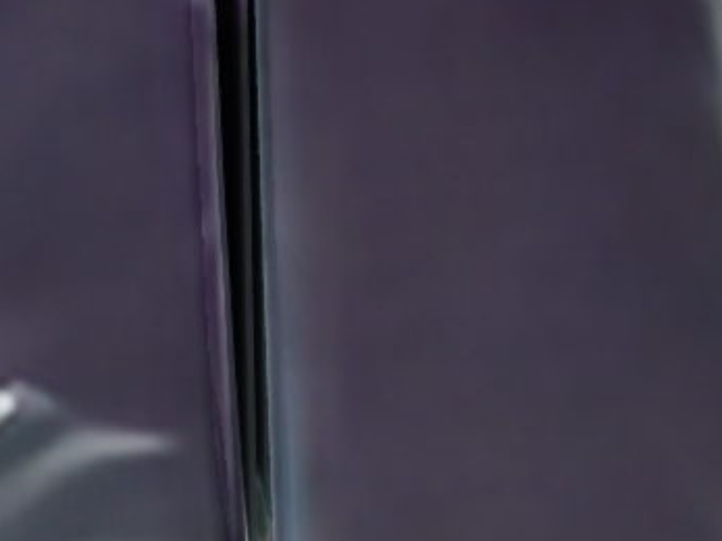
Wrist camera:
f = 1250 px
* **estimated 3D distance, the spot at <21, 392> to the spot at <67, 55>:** 4.9 cm
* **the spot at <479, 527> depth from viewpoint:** 17.4 cm
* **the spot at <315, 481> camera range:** 17.4 cm
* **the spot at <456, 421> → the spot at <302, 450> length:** 2.2 cm
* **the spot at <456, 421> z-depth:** 17.5 cm
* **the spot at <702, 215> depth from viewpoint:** 18.2 cm
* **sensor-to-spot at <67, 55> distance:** 18.1 cm
